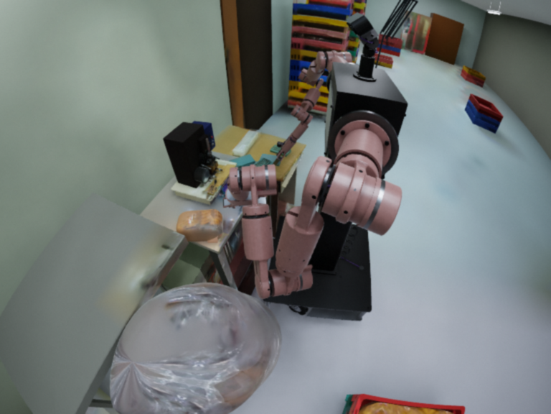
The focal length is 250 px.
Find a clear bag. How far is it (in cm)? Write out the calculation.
Position in the image: (197, 227)
Endpoints: (176, 226), (223, 226)
Size in pixels = 223 - 176 = 47 px
Real size ≈ 17.7 cm
Distance from the camera = focal length * real size / size in pixels = 250 * 17.7 / 47 = 94.1 cm
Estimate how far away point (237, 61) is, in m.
1.947
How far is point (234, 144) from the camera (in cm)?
159.8
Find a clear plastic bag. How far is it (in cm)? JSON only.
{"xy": [227, 358], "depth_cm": 58.4}
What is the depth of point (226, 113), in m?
2.114
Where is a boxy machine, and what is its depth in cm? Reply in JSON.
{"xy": [197, 169], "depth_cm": 98.1}
